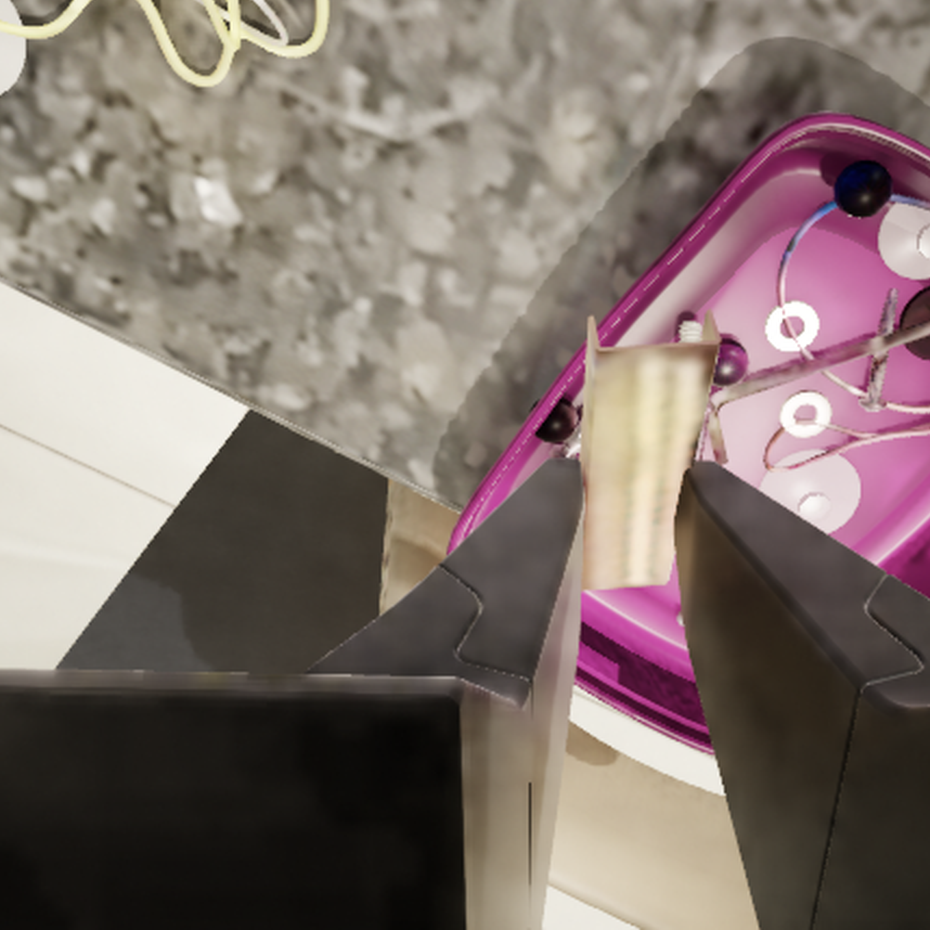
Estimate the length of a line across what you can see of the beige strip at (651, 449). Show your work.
Real span ≈ 1.3 cm
Endpoints: (580, 445), (695, 453)
Span in pixels = √((695 - 580)² + (453 - 445)²) = 115 px
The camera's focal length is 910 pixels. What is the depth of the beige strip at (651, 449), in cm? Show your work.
Distance = focal length × real span / span in pixels = 910 × 1.3 / 115 = 10.3 cm
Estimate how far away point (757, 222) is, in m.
0.237
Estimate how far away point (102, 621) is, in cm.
41.5
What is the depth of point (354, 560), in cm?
52.4
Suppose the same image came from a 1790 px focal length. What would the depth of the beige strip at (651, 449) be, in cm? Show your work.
Distance = focal length × real span / span in pixels = 1790 × 1.3 / 115 = 20.2 cm
